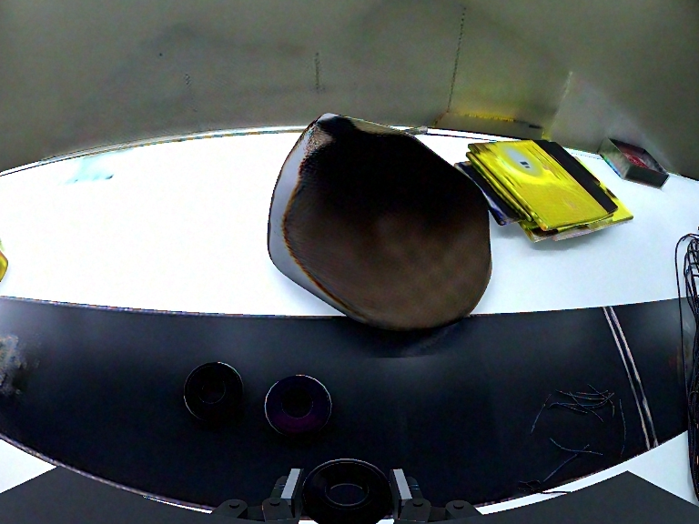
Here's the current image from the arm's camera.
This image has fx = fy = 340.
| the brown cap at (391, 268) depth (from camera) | 11 inches. |
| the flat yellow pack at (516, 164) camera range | 16 inches. |
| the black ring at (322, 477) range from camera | 6 inches. |
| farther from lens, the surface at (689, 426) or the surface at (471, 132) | The surface at (471, 132). |
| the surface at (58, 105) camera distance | 18 inches. |
